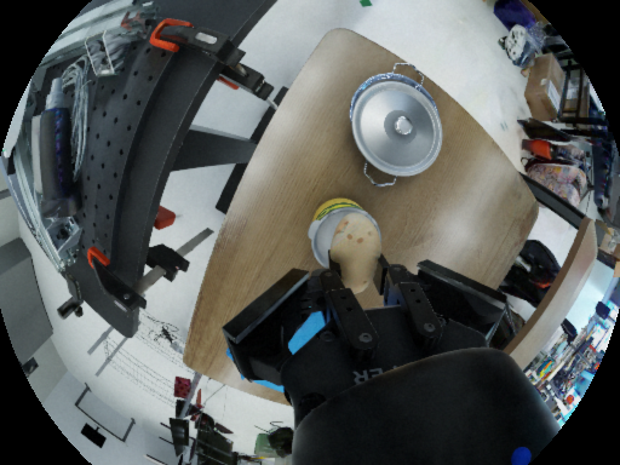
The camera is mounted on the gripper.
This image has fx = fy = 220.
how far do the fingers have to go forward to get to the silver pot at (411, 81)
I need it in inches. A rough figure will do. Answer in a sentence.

Along the tool axis, the silver pot at (411, 81) sits beyond the tool tip by 2 inches.

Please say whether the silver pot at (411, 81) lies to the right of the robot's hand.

yes

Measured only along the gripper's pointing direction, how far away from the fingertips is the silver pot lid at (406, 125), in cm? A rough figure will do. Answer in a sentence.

Projected onto the approach axis, the distance from the fingertips to the silver pot lid at (406, 125) comes to 4 centimeters.

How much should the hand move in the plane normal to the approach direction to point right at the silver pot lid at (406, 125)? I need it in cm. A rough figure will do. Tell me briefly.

Go 6 centimeters to the right and 11 centimeters up.

